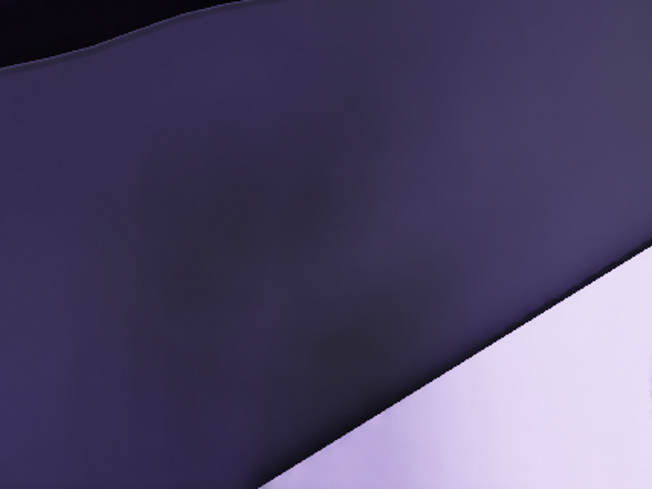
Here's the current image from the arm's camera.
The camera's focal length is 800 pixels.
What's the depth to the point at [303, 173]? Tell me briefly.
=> Roughly 248 mm from the viewpoint.
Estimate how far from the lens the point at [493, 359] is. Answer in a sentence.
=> It's about 222 mm away.
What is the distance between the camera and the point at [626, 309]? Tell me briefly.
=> Roughly 226 mm from the viewpoint.
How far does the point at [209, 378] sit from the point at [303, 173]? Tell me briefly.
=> 68 mm
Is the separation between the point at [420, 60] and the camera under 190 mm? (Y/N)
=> N
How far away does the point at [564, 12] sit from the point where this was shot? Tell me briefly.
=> 260 mm, roughly.
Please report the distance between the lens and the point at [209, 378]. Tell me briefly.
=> Somewhere near 228 mm.
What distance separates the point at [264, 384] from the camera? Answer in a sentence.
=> Its depth is about 227 mm.
